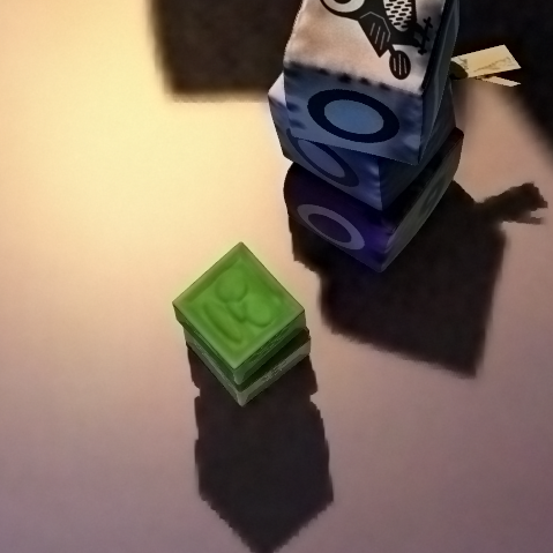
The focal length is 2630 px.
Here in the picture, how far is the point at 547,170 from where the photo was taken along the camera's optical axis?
1656 mm

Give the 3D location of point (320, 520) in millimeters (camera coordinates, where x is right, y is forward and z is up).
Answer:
(27, 1595, -148)

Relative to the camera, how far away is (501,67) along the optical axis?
1535 millimetres

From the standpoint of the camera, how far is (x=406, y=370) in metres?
1.62

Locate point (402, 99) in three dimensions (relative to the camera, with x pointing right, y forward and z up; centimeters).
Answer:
(6.8, 142.5, 9.6)

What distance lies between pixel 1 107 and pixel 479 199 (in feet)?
1.01

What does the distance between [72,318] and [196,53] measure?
0.19 meters

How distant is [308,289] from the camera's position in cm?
163.4

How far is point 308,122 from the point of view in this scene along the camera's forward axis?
147.9cm

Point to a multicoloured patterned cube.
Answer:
(308, 199)

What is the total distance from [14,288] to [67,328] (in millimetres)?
42

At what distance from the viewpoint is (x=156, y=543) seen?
1591 millimetres

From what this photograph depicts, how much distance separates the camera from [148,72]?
1672 mm

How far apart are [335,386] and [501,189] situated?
0.542 ft

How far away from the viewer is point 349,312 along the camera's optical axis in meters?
1.63

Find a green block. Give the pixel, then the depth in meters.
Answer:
[238, 304], 1.465 meters
